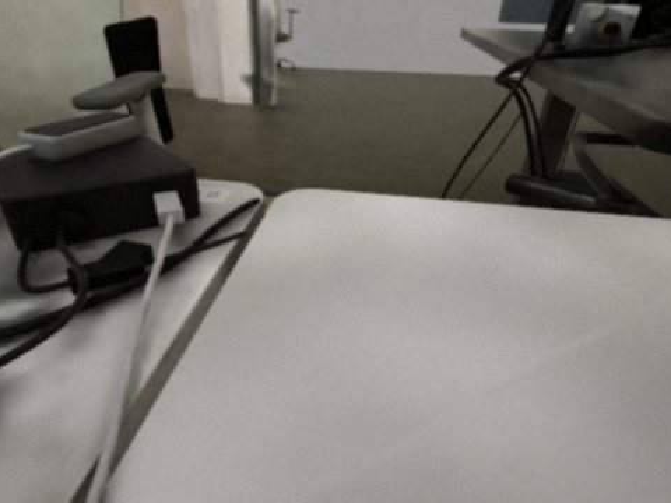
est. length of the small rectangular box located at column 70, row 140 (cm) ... 8
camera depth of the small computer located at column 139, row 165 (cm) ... 31
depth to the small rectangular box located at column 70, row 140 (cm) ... 31
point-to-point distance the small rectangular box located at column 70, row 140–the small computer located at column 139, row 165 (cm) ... 6
